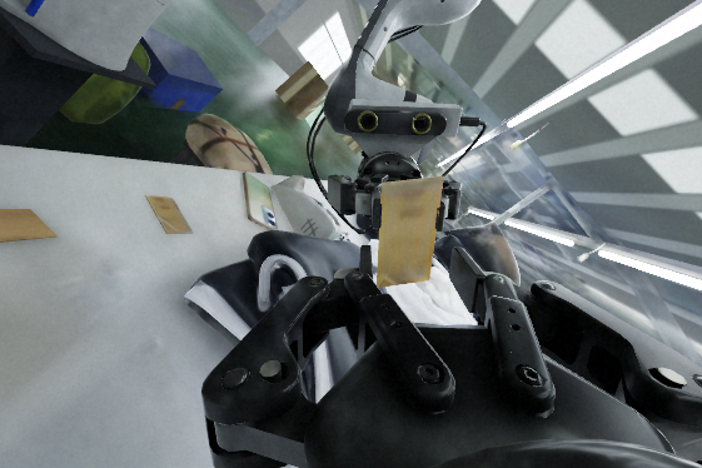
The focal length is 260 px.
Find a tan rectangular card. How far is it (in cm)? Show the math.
Location: (411, 217)
Endpoints: (407, 283), (412, 178)
Size in pixels = √((412 - 407)² + (283 - 178)²) = 105 px
Real size ≈ 7.5 cm
Depth = focal length × real size / size in pixels = 260 × 7.5 / 105 = 18.6 cm
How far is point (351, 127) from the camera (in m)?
0.310
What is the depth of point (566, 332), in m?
0.109
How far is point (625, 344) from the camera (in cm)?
8.2
